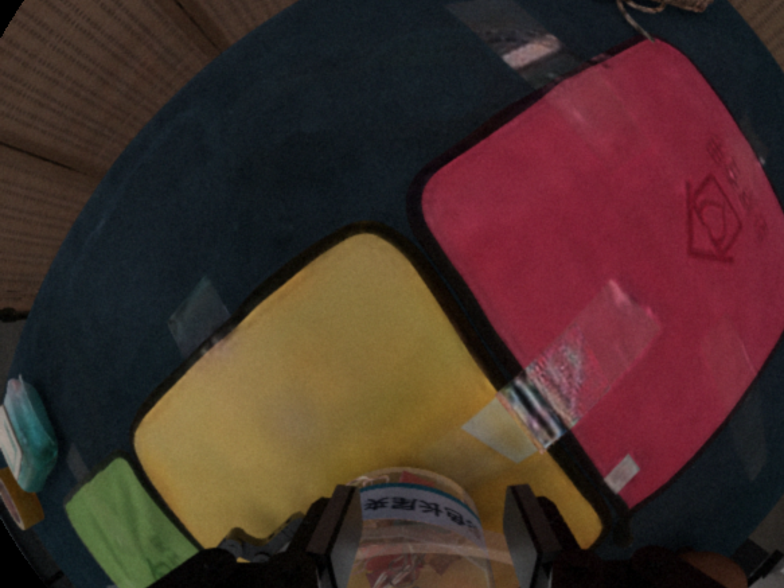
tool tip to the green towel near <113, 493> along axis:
8 centimetres.
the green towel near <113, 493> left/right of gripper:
Left.
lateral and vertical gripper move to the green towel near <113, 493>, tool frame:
Left: 30 centimetres, then down: 12 centimetres.
